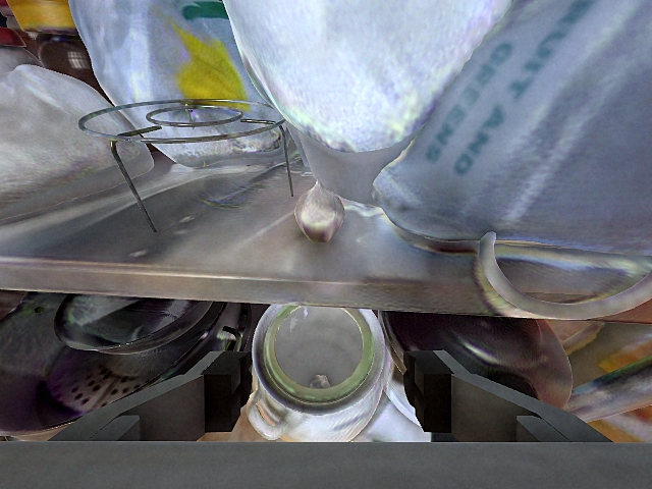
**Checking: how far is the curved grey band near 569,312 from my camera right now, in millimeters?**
That's 105 millimeters.

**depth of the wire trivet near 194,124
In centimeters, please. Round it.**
About 16 centimeters.

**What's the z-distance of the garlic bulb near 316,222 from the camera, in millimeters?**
151 millimeters, roughly.

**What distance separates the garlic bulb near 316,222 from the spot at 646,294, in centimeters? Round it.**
It's about 19 centimeters.

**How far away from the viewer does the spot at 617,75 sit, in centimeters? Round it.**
8 centimeters from the camera.

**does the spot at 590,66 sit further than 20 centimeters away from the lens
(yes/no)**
no

